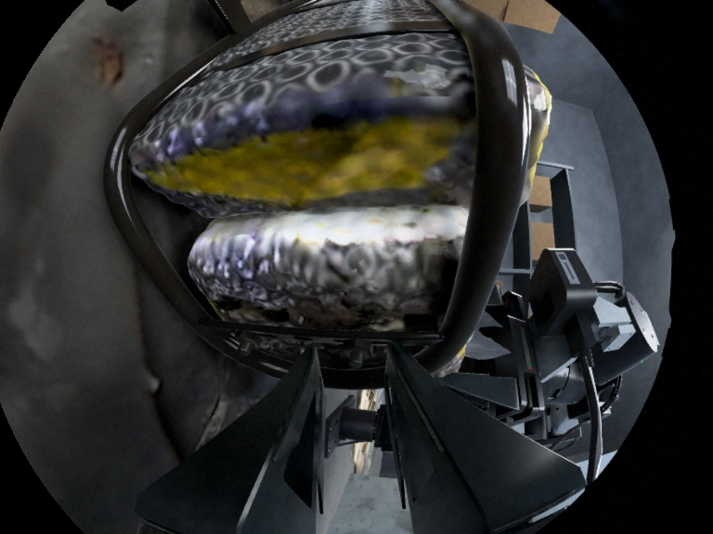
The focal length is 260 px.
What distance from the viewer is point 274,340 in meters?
0.130

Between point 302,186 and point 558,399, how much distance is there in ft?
0.812

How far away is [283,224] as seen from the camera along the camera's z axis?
0.320ft

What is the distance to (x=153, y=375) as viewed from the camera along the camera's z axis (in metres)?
0.088

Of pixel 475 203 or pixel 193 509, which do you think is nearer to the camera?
pixel 193 509

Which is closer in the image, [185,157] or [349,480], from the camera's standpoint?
[185,157]

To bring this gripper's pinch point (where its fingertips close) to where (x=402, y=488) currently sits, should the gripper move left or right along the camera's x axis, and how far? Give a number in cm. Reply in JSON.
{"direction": "right", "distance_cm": 1.7}

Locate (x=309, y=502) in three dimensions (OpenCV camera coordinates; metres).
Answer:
(-0.015, 0.075, 0.059)

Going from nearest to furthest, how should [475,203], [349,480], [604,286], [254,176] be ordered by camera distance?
[475,203] → [254,176] → [604,286] → [349,480]

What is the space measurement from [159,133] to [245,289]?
7.0cm

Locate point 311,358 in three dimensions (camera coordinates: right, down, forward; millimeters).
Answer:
(-15, 31, 85)

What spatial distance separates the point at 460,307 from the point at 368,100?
0.062 metres

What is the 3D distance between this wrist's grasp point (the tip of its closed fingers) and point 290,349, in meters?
0.050

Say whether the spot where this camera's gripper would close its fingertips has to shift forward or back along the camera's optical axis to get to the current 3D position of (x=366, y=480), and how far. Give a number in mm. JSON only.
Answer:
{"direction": "forward", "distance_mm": 452}

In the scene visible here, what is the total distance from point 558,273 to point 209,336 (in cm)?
18.5

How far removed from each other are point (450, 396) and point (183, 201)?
115mm

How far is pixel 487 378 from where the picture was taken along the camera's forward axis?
13.1cm

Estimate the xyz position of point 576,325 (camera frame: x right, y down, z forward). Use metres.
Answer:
(0.116, 0.031, 0.102)

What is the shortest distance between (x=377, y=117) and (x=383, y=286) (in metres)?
0.053

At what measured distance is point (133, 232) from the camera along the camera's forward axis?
0.239 ft

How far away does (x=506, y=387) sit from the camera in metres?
0.125

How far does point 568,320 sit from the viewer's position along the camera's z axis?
0.360 ft

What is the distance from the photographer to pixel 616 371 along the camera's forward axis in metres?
0.118

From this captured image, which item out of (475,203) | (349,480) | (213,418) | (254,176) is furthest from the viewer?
(349,480)

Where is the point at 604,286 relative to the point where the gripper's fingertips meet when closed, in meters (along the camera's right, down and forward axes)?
(0.217, -0.018, 0.057)

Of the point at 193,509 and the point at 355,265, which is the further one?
the point at 355,265

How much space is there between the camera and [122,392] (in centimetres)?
6.9
